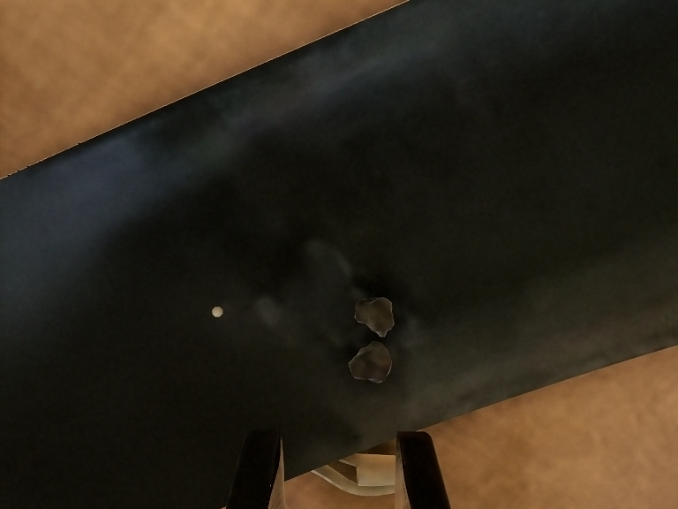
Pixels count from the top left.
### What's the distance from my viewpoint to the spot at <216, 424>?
191 mm

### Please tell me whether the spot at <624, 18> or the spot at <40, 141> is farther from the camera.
the spot at <40, 141>

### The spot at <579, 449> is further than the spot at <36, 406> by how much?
41 mm

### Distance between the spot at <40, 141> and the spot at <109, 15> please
38 mm

